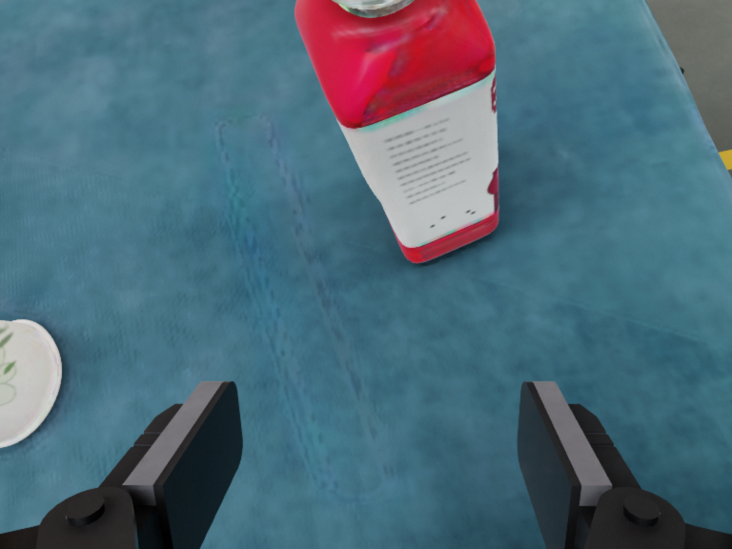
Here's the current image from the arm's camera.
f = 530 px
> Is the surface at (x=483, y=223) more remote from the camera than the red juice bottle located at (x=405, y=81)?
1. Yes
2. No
1
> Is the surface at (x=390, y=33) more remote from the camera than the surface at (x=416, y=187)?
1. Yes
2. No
2
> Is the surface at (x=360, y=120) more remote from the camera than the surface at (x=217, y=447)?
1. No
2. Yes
2
